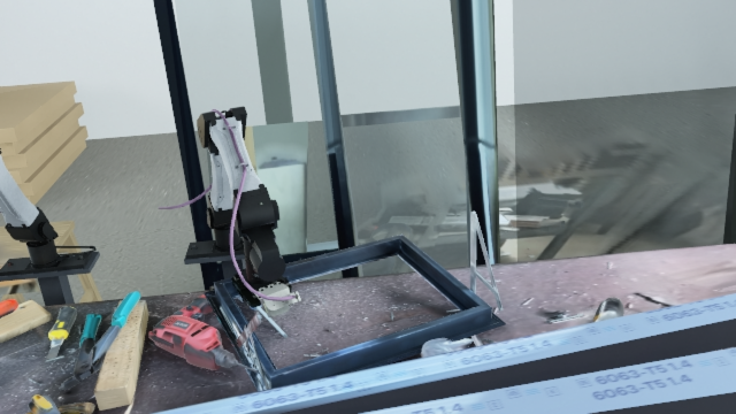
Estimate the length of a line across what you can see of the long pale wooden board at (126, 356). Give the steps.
Real span ~ 6.6 cm
Opposite edges: (107, 351), (140, 360)
Span in pixels = sqrt((140 - 107)**2 + (360 - 351)**2) = 34 px
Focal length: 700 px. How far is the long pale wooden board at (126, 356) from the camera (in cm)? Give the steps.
Distance from the camera = focal length * real span / span in pixels = 700 * 6.6 / 34 = 135.9 cm
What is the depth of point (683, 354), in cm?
129.9
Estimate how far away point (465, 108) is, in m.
2.494
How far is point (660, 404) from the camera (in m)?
1.096
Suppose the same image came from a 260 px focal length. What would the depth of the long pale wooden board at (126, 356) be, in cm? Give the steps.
Distance from the camera = focal length * real span / span in pixels = 260 * 6.6 / 34 = 50.5 cm
